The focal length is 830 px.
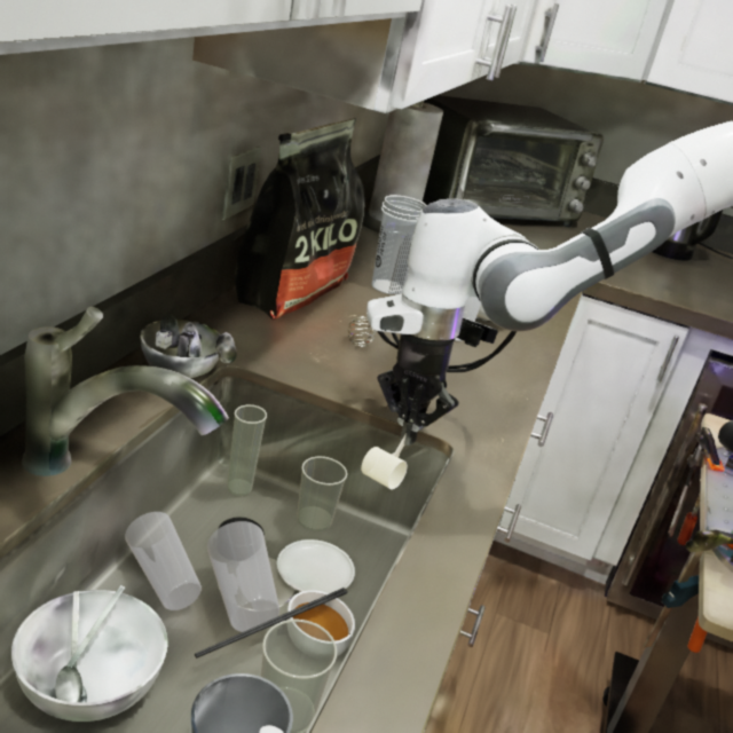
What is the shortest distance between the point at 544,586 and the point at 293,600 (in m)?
1.49

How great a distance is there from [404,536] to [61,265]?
0.67 meters

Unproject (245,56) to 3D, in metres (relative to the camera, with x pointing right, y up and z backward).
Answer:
(-0.175, 0.449, -1.207)

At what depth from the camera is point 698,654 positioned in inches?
91.33

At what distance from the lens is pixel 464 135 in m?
2.12

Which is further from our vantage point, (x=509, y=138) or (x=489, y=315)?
(x=509, y=138)

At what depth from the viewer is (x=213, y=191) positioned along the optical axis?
4.726ft

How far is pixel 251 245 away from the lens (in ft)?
4.92

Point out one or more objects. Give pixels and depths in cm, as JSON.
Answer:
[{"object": "tumbler", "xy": [252, 431], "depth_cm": 129.3}, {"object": "translucent container", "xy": [155, 545], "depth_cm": 113.5}, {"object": "drinking glass", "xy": [313, 498], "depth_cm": 128.1}, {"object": "white measuring scoop", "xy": [377, 462], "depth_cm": 120.0}]

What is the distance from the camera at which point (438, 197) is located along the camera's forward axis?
2.25 meters

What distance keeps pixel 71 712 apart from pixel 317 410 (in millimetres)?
576

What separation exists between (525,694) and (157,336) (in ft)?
4.52

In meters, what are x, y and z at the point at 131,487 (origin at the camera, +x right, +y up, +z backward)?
(-0.324, -0.166, -1.147)

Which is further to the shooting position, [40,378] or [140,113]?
[140,113]

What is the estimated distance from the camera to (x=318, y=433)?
4.406 feet

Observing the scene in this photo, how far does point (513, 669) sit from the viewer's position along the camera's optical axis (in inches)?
84.22

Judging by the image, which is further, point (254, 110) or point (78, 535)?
point (254, 110)

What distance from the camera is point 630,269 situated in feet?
7.15
